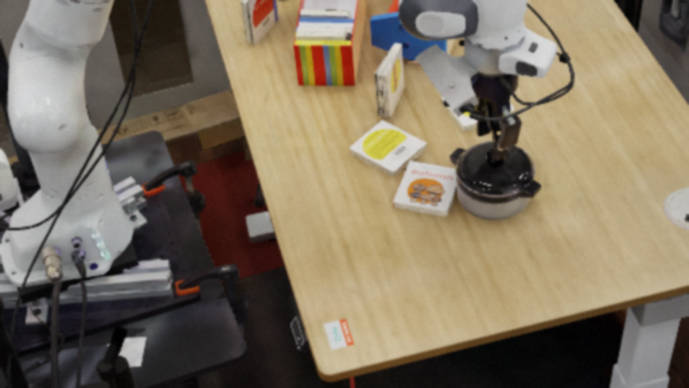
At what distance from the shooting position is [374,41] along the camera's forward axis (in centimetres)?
217.0

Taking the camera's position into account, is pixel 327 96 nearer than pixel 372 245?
No

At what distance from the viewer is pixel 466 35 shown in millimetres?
1646

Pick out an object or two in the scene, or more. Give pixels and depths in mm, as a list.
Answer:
- gray toy pot (477, 206): 1877 mm
- flat white book (377, 147): 2011 mm

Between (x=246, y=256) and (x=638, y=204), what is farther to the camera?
(x=246, y=256)

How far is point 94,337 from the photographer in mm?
1950

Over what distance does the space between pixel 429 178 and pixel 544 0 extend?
1.802 feet

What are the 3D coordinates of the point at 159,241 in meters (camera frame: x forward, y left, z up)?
(2.081, 0.326, -0.084)

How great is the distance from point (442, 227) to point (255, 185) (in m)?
1.413

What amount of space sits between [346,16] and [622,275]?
27.64 inches

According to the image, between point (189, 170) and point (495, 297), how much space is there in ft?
2.233

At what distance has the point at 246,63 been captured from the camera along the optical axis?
221.6 cm

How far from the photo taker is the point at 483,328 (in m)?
1.739

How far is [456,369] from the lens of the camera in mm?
2771

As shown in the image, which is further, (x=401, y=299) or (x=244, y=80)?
(x=244, y=80)

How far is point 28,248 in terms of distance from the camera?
191.8 cm

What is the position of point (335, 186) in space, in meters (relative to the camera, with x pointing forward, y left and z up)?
(1.969, 0.015, 0.012)

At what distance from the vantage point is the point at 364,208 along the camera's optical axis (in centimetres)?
192.9
